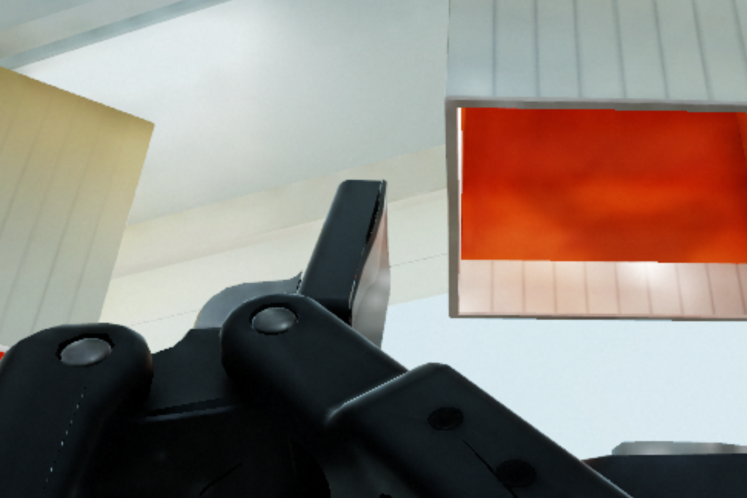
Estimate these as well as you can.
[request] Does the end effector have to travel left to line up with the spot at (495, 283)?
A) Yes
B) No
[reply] A
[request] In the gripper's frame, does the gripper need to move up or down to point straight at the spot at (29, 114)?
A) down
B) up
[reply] A
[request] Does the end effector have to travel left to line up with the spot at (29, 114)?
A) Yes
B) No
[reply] A
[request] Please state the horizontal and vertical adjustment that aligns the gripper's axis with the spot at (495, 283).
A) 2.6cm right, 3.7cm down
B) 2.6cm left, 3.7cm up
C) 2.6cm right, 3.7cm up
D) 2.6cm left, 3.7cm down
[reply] D
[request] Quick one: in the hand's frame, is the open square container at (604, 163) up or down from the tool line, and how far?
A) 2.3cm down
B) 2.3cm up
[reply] A
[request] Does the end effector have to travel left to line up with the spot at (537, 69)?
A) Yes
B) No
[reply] A
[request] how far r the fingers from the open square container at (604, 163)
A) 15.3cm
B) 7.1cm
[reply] B
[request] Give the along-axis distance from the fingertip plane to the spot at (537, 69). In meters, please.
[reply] 0.005m
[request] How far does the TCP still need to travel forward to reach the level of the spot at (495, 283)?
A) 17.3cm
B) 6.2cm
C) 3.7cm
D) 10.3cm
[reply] C
